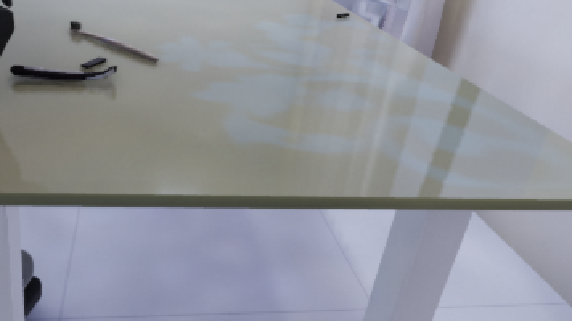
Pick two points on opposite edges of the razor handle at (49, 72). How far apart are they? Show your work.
Real span ≈ 10.8 cm
Edge pixels: (11, 72), (112, 74)
Apparent span = sqrt((112 - 11)^2 + (74 - 72)^2) = 101 px
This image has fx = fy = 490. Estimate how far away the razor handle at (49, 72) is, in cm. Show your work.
Depth = focal length * real span / apparent span = 490 * 10.8 / 101 = 52.4 cm
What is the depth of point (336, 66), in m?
0.727
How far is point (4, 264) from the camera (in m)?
0.514
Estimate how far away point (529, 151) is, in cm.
52.4
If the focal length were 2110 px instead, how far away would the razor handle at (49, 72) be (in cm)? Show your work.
Depth = focal length * real span / apparent span = 2110 * 10.8 / 101 = 225.6 cm
